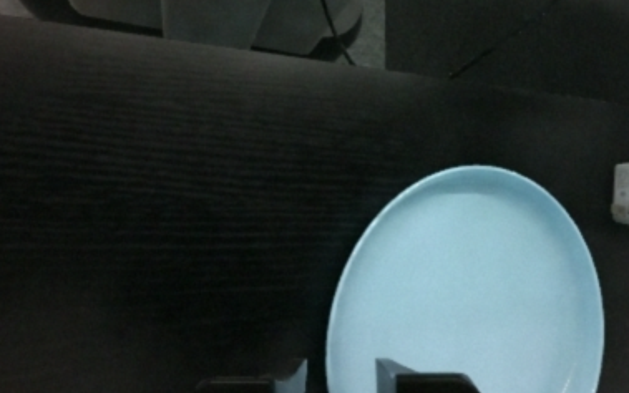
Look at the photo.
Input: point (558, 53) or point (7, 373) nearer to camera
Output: point (7, 373)
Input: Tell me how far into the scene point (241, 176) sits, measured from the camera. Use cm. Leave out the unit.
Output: 20.8
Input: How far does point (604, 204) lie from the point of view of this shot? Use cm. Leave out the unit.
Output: 28.2
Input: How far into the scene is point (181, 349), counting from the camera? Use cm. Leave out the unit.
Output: 19.9
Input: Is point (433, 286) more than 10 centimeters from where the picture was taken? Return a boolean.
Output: true
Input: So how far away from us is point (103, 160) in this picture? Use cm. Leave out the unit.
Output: 19.2
